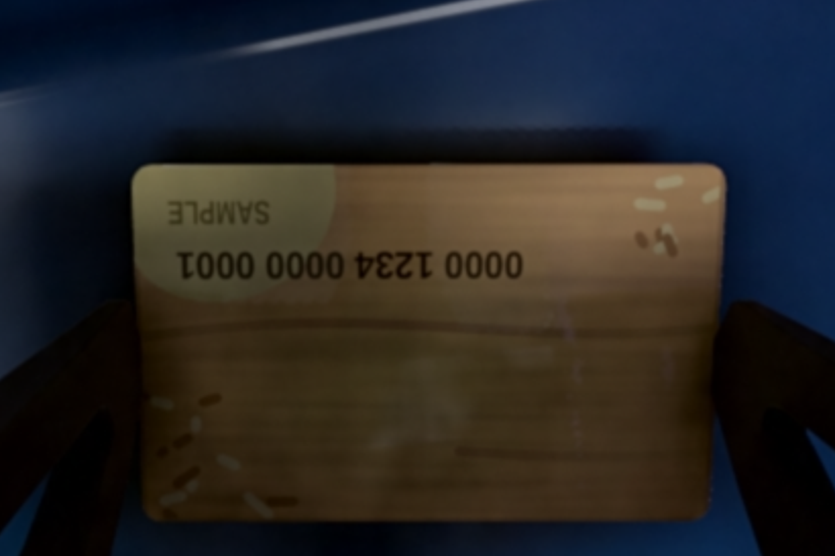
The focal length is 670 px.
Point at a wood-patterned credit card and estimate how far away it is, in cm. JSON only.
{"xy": [442, 412], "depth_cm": 10.1}
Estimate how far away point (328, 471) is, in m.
0.102
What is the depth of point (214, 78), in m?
0.115
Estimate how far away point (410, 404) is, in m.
0.101
